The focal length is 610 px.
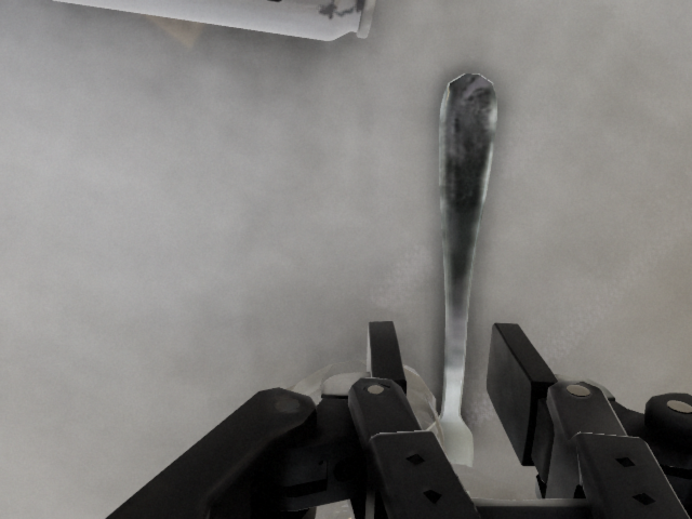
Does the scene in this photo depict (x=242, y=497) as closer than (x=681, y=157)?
Yes

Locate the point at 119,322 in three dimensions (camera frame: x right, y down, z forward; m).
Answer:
(-0.080, 0.022, 0.215)

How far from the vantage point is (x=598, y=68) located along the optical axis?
0.621 ft

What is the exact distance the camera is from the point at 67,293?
21.1 cm

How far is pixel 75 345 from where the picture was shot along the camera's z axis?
217 mm

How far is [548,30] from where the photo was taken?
0.186 m

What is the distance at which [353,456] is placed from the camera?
0.121 meters

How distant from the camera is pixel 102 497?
237mm

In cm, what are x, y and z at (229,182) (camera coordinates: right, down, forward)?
(-3.8, -2.5, 20.0)

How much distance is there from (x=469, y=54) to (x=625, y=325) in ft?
0.364

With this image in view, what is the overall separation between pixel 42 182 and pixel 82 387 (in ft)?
0.250

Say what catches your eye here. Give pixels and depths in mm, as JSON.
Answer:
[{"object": "utensil", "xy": [466, 137], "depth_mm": 192}]

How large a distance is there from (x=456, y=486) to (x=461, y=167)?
0.411ft

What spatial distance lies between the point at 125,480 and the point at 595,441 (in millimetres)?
193

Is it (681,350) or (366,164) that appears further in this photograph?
(681,350)

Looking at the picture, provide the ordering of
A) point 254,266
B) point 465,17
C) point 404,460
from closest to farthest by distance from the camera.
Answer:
point 404,460 < point 465,17 < point 254,266

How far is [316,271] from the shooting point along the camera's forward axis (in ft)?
0.690

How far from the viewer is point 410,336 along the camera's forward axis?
0.219m
